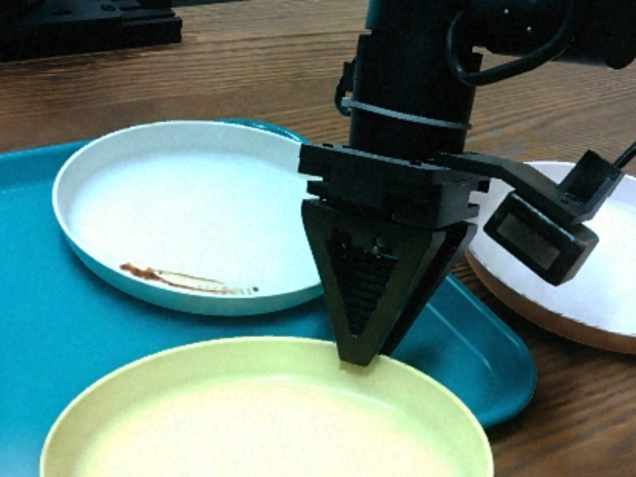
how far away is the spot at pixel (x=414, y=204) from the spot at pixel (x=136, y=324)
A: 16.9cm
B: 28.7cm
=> A
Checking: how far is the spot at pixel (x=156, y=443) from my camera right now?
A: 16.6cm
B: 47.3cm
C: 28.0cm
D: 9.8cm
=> B
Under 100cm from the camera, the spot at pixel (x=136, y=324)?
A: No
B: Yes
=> B
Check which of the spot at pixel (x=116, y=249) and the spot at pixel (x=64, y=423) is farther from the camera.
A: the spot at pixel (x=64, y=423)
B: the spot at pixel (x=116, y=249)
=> B
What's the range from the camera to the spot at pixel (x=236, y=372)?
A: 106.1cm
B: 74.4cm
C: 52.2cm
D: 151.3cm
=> C
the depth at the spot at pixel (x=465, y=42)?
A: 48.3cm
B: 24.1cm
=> A
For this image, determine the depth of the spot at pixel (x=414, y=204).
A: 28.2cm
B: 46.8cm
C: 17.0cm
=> B
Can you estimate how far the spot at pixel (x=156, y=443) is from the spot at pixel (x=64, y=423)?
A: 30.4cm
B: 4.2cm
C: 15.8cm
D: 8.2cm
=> B
